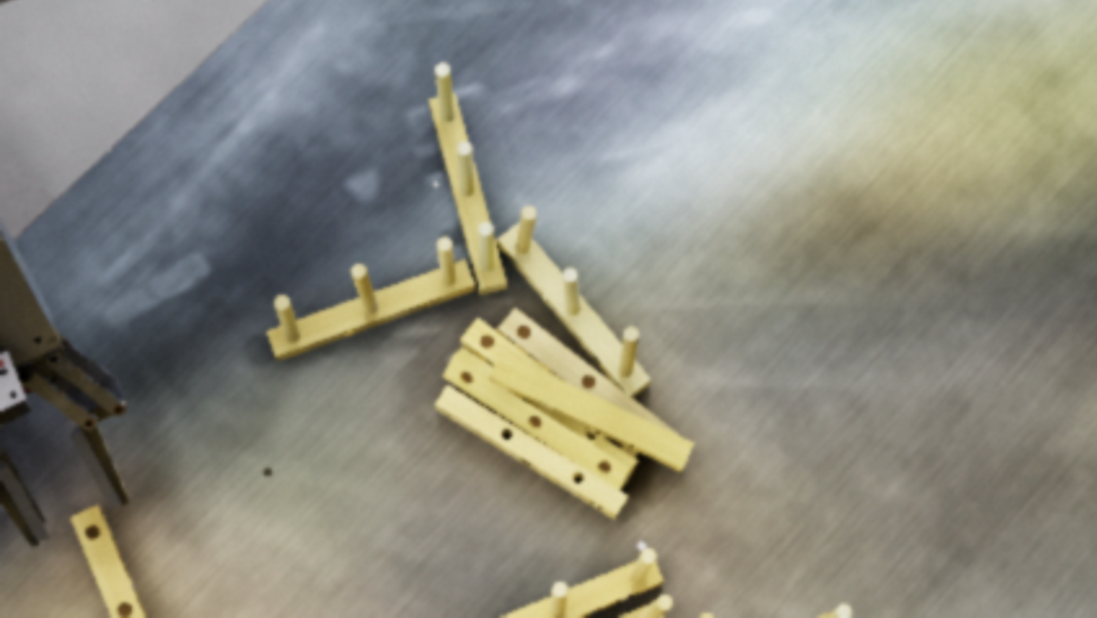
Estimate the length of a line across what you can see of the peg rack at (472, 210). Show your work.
Real span ≈ 15.4 cm
Opposite edges: (434, 67), (495, 291)
Apparent span = √((495 - 434)² + (291 - 67)²) = 232 px
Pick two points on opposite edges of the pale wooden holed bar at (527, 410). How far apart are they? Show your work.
Real span ≈ 13.6 cm
Opposite edges: (450, 360), (628, 476)
Apparent span = √((628 - 450)² + (476 - 360)²) = 212 px
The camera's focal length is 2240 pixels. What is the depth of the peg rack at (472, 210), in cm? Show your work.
Depth = focal length × real span / apparent span = 2240 × 15.4 / 232 = 148.7 cm
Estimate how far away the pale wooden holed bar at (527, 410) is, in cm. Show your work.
Depth = focal length × real span / apparent span = 2240 × 13.6 / 212 = 143.7 cm
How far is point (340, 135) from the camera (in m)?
1.49
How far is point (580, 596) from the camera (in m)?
1.40
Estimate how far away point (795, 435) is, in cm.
144.8
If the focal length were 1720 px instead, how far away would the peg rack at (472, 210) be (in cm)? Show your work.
Depth = focal length × real span / apparent span = 1720 × 15.4 / 232 = 114.2 cm
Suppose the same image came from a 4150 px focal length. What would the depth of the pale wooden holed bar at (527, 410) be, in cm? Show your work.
Depth = focal length × real span / apparent span = 4150 × 13.6 / 212 = 266.2 cm
